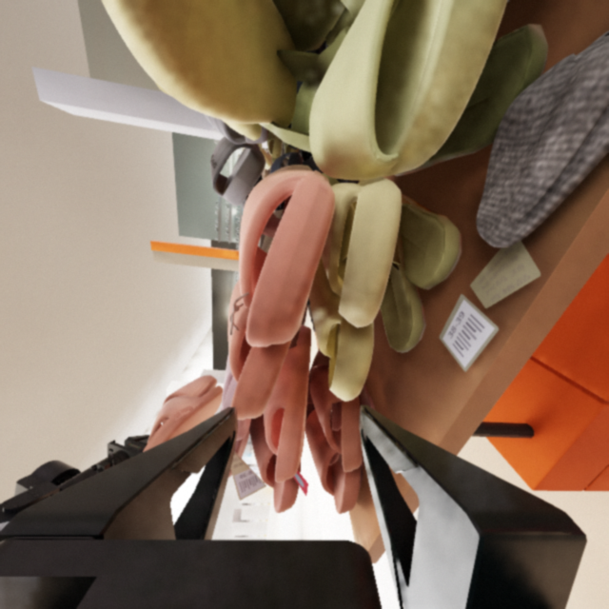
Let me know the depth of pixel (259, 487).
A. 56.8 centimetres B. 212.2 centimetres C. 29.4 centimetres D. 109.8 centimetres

C

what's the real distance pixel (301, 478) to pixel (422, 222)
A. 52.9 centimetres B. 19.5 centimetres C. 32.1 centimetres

C

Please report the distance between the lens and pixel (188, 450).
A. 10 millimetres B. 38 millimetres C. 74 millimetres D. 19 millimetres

C

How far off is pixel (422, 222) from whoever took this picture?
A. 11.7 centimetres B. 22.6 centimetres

B

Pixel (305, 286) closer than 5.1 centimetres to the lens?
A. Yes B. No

B

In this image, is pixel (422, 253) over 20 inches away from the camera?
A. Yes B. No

B

